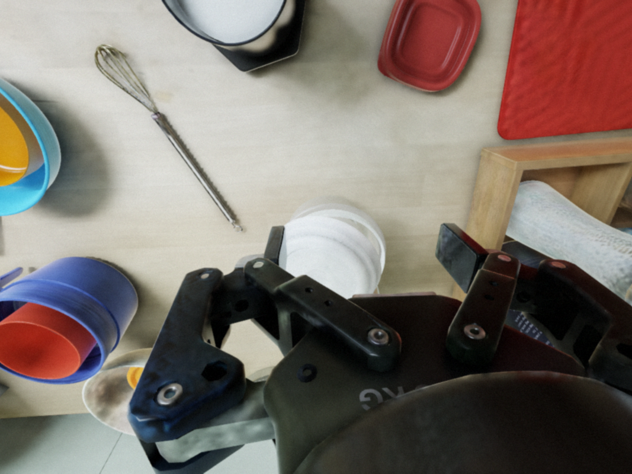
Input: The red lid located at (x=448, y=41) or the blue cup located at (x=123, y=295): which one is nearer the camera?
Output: The red lid is nearer the lens.
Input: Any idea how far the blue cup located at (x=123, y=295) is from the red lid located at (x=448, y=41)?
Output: Close to 0.376 m.
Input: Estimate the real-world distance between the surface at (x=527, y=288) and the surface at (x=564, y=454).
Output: It comes to 0.100 m.
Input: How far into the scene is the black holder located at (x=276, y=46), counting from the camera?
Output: Close to 0.208 m.
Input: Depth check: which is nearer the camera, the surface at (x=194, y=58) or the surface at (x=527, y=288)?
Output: The surface at (x=527, y=288) is the nearer one.
